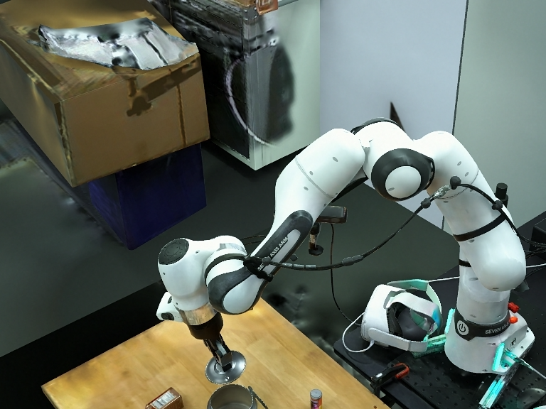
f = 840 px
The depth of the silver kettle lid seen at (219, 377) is 1.86 meters.
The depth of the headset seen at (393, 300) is 2.07 meters.
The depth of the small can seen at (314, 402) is 1.90 meters.
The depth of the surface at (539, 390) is 1.94 meters.
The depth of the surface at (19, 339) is 3.25 meters.
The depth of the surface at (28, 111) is 3.42 meters.
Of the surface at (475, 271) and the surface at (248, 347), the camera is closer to the surface at (475, 271).
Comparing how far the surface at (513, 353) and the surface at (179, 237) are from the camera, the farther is the surface at (179, 237).
